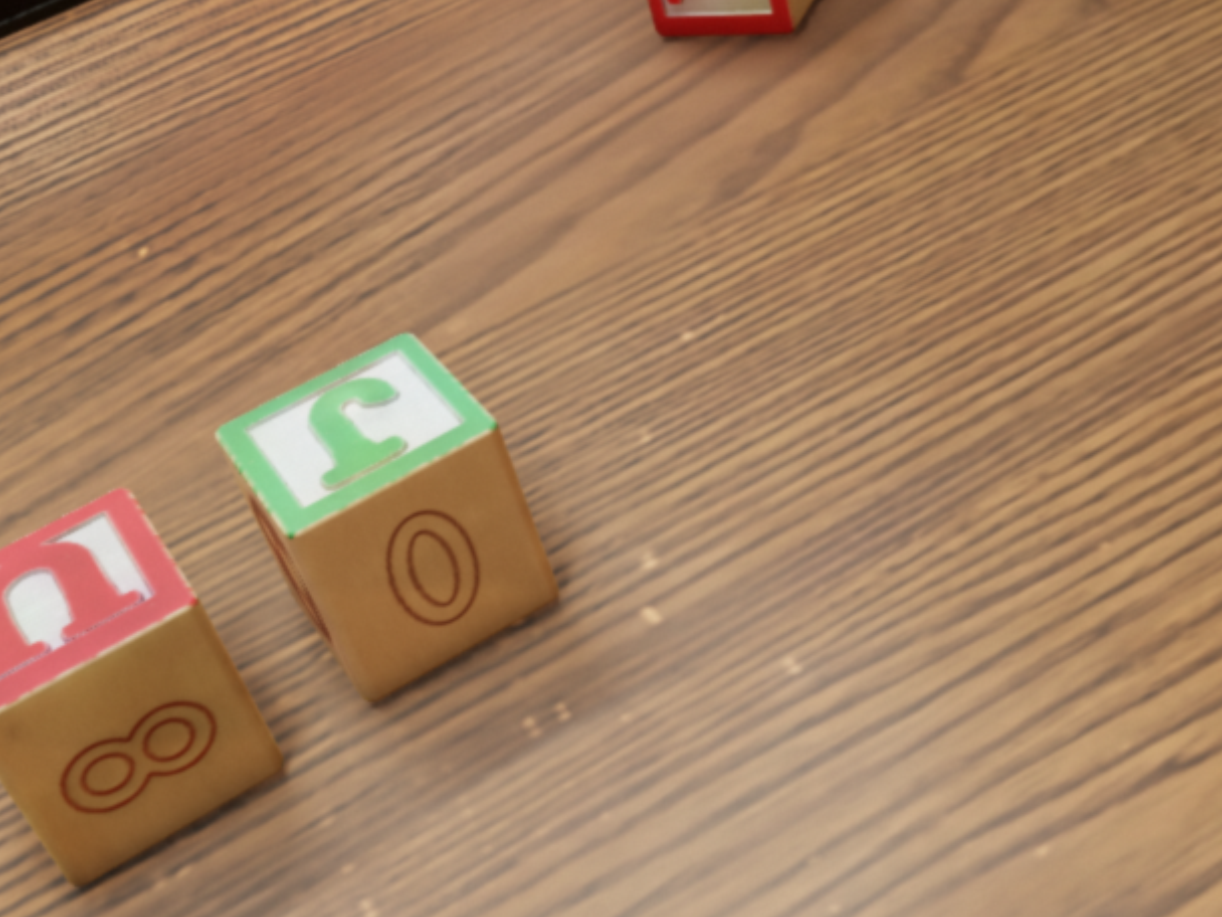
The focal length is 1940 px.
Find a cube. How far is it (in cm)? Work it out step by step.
Location: (362, 495)
Opposite edges: (324, 372), (467, 649)
Size in pixels = √((467 − 324)² + (649 − 372)²) = 312 px
True size ≈ 4.1 cm
Distance = focal length × true size / size in pixels = 1940 × 4.1 / 312 = 25.5 cm
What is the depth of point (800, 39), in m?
0.369
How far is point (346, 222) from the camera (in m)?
0.354
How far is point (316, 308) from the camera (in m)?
0.333
